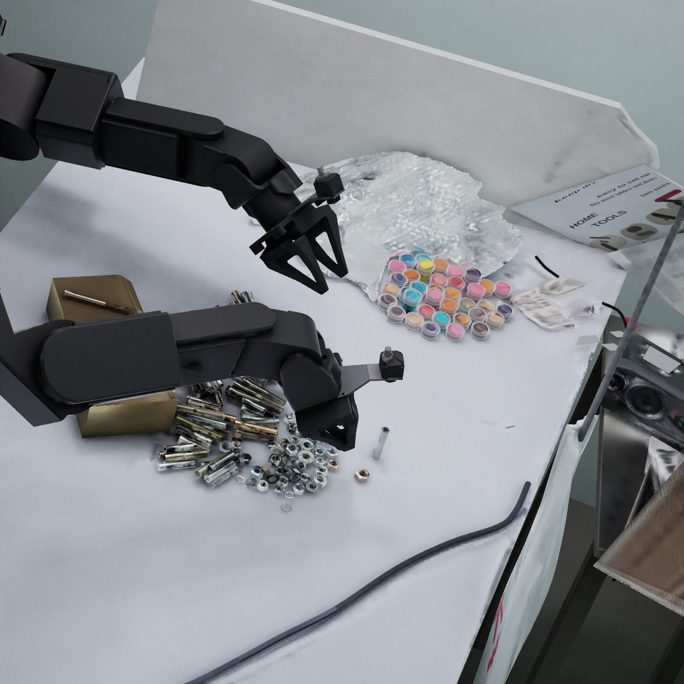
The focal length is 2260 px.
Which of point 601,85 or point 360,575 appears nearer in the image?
point 360,575

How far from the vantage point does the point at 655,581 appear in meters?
2.78

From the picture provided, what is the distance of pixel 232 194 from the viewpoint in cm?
276.3

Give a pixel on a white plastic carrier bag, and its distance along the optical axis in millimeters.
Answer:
[534,585], 2462 millimeters

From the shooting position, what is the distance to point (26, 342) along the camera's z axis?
2326 mm

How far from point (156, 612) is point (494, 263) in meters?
0.80

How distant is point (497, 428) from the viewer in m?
2.84

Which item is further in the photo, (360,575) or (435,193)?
(435,193)

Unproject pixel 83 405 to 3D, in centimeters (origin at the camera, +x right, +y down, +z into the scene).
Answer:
(-26.9, 6.7, 235.5)

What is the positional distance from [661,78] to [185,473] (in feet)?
3.63

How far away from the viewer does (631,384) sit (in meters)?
2.95

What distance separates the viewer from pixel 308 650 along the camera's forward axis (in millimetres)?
2496

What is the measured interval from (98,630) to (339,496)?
1.232ft

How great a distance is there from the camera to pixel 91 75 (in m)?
2.82

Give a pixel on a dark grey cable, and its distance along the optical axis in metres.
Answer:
[447,544], 2.659 metres

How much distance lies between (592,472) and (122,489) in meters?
1.41

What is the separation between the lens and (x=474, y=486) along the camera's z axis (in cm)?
275.3

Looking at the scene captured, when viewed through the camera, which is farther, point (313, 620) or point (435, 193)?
point (435, 193)

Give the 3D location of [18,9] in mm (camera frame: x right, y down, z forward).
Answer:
(-520, -534, 3633)
